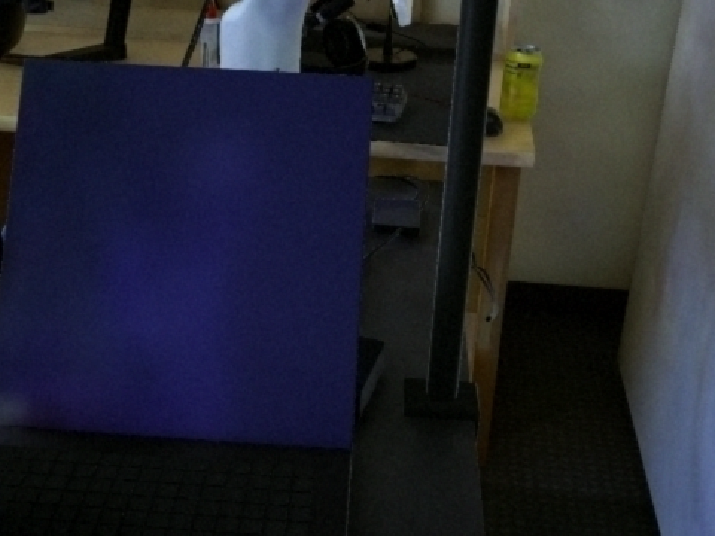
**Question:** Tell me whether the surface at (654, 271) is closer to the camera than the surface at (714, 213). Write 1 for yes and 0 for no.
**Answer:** 0

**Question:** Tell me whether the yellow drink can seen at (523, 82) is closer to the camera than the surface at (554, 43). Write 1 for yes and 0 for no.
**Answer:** 1

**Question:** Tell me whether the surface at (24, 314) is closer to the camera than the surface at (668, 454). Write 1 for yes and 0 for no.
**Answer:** 1

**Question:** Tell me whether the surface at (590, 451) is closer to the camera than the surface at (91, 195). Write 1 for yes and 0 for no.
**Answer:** 0

